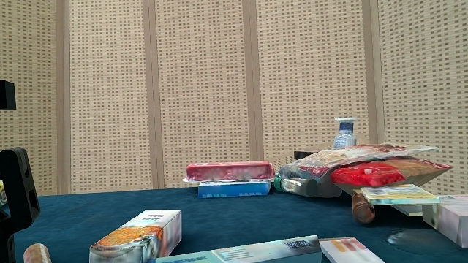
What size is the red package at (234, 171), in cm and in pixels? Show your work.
Real size ≈ 19.6 cm
Edges: (187, 173), (274, 170)
Apparent size = √((274 - 187)² + (173 - 170)²) = 87 px
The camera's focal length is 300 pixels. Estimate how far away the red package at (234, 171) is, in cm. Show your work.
Depth = focal length × real size / apparent size = 300 × 19.6 / 87 = 67.6 cm
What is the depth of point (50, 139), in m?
1.46
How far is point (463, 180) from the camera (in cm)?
102.3
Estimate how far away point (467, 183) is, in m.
1.01
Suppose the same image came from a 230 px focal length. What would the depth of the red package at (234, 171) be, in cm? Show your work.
Depth = focal length × real size / apparent size = 230 × 19.6 / 87 = 51.8 cm
